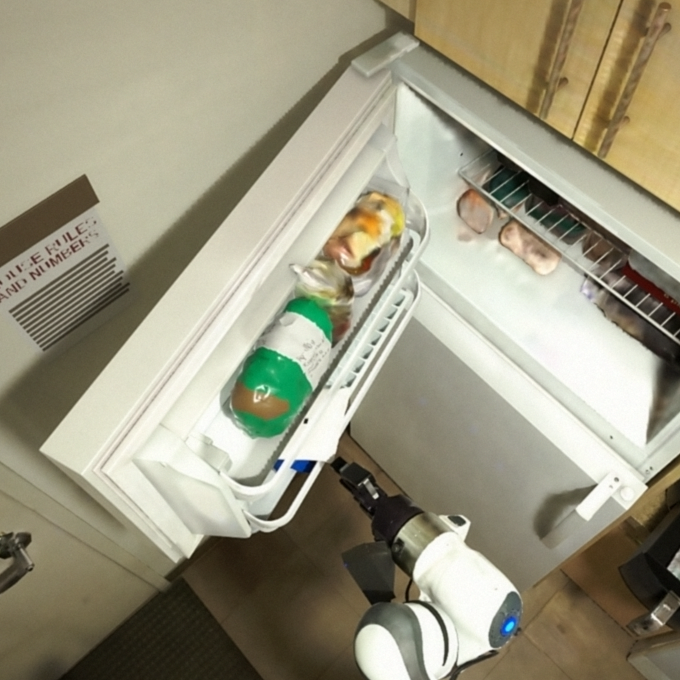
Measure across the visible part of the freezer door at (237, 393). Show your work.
Actual span ≈ 68.0 cm
Opposite edges: (128, 529), (408, 183)
Span in pixels = √((408 - 128)² + (529 - 183)²) = 445 px
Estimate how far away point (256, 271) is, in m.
0.938
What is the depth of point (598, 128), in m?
0.885
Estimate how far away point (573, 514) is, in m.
1.280
